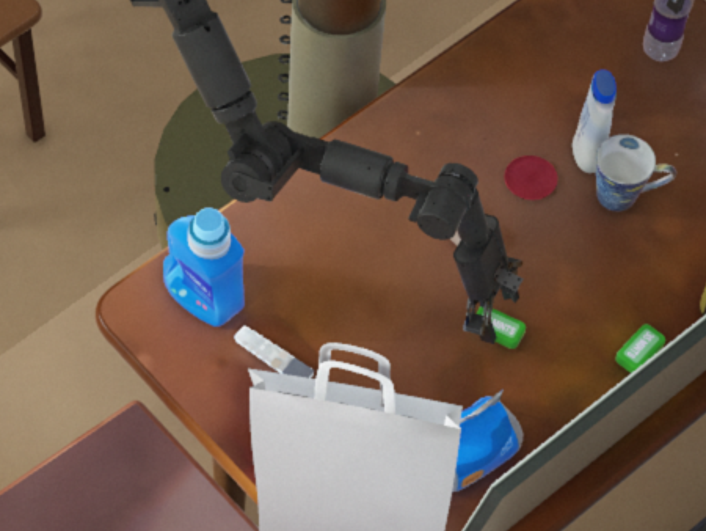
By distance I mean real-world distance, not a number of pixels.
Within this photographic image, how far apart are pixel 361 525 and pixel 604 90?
81.1cm

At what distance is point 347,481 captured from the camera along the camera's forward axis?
314.0cm

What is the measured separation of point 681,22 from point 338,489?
3.490 ft

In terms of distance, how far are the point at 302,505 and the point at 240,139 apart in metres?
0.543

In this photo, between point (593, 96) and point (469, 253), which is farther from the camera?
point (593, 96)

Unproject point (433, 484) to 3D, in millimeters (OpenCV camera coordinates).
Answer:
(115, 311, 3111)

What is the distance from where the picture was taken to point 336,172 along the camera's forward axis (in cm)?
319.0

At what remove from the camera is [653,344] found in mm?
3463

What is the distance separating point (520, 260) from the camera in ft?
11.271

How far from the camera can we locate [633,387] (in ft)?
9.961

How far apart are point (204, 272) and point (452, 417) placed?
0.516 metres

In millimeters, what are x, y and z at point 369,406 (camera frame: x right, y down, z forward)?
(23, 198, 3083)

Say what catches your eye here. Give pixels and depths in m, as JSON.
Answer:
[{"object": "white gift bag", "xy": [363, 453], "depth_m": 3.085}, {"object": "patterned mug", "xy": [614, 186], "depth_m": 3.530}, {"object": "large blue liquid bottle", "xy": [206, 274], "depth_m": 3.335}]

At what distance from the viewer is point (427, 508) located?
3156 mm

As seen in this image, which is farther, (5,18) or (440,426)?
(5,18)

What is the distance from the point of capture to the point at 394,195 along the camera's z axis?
10.433 ft

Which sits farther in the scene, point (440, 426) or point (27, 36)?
point (27, 36)

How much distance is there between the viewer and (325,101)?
12.297 ft
